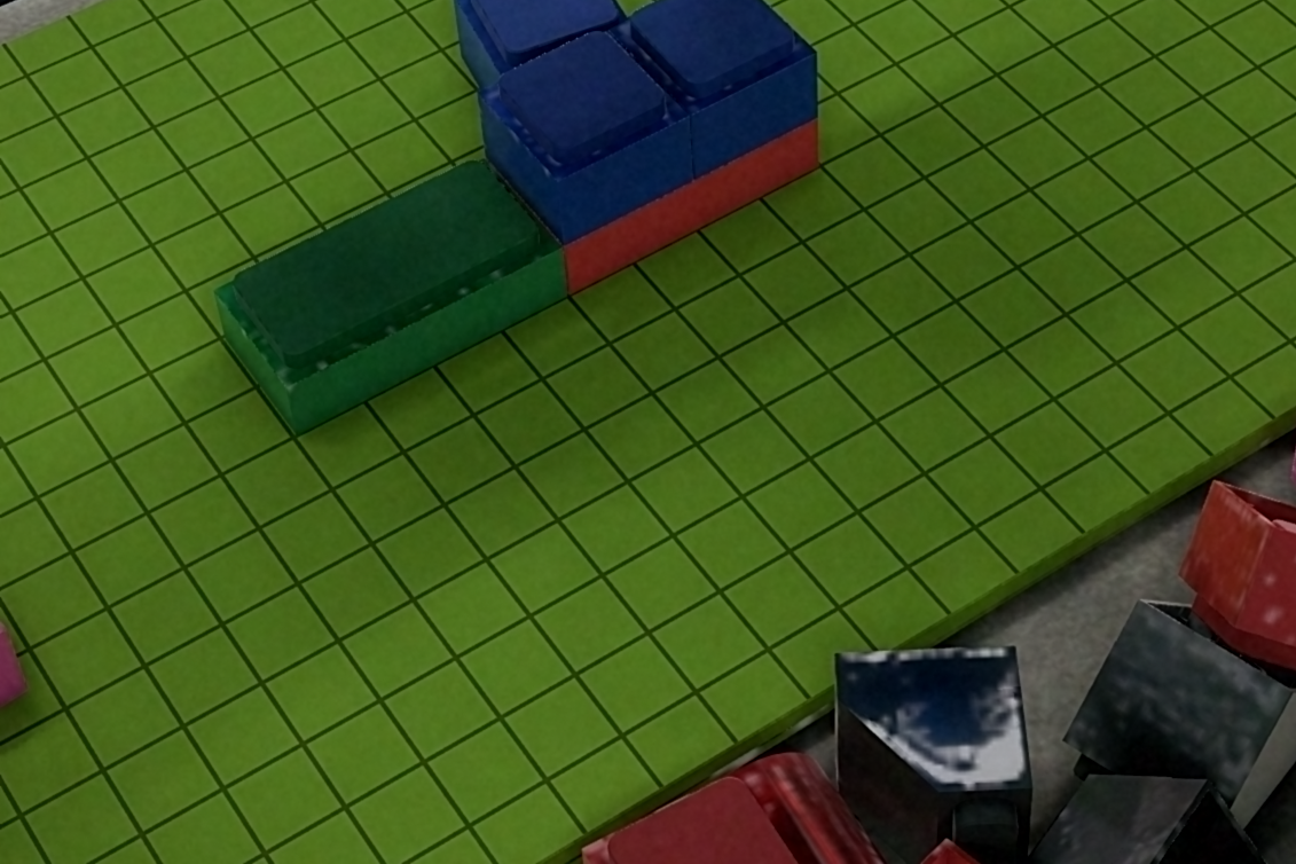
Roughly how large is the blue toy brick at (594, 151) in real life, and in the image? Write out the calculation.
True span ≈ 3.7 cm
Endpoints: (545, 53), (627, 214)
Span in pixels = √((627 − 545)² + (214 − 53)²) = 181 px
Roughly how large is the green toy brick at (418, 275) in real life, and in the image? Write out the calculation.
True span ≈ 6.5 cm
Endpoints: (245, 365), (535, 216)
Span in pixels = √((535 − 245)² + (365 − 216)²) = 326 px
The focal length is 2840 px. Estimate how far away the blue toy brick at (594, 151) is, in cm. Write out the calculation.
Distance from the camera = focal length × true span ÷ span in pixels = 2840 × 3.7 ÷ 181 = 58.1 cm
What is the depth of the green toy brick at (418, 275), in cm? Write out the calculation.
Distance from the camera = focal length × true span ÷ span in pixels = 2840 × 6.5 ÷ 326 = 56.6 cm
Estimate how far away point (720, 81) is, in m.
0.581
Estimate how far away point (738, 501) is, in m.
0.551
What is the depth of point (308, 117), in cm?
63.0
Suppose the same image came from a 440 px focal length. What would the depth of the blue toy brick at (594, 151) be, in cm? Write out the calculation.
Distance from the camera = focal length × true span ÷ span in pixels = 440 × 3.7 ÷ 181 = 9.0 cm
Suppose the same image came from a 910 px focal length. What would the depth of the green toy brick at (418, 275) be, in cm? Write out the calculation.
Distance from the camera = focal length × true span ÷ span in pixels = 910 × 6.5 ÷ 326 = 18.1 cm
